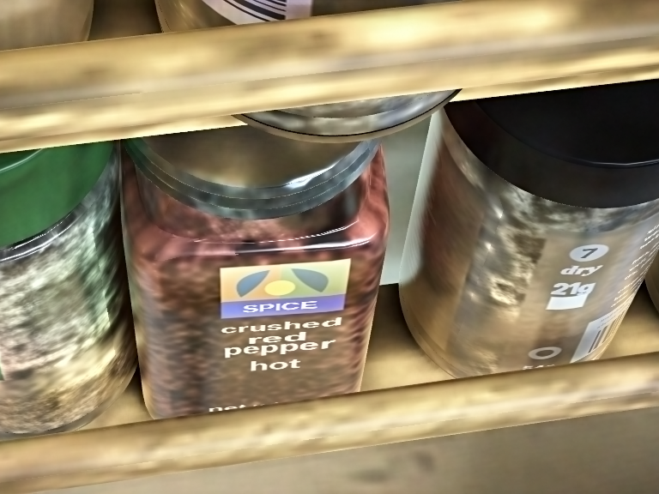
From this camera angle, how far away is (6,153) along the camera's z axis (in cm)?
25.7

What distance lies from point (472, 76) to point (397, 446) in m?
0.38

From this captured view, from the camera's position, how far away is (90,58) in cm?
19.5

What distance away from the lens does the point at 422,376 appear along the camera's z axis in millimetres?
367

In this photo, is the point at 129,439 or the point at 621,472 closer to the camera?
the point at 129,439

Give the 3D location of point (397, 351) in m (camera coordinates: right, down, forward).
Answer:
(0.014, 0.021, 0.369)

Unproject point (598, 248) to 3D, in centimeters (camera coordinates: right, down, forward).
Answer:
(4.4, 0.0, 30.0)

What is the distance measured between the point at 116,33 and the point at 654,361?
0.13 m

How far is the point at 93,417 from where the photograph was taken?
0.35 meters

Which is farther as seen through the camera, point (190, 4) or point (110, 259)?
point (110, 259)

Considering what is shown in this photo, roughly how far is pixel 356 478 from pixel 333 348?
251 mm

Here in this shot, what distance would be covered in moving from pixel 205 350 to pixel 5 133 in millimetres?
129

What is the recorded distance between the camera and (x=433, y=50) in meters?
0.20

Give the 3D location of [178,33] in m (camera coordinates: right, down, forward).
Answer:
(-0.016, -0.023, 0.198)

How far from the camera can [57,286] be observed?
11.67 inches

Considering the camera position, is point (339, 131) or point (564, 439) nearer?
point (339, 131)

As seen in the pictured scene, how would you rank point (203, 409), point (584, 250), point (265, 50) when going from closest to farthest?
point (265, 50) → point (584, 250) → point (203, 409)

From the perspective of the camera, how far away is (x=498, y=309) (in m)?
0.33

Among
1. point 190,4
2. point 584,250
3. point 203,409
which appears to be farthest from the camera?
point 203,409

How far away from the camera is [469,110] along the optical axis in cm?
27.6

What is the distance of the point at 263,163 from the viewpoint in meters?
0.27

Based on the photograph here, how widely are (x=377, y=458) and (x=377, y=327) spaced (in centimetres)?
20.8

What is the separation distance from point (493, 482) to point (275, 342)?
10.45 inches
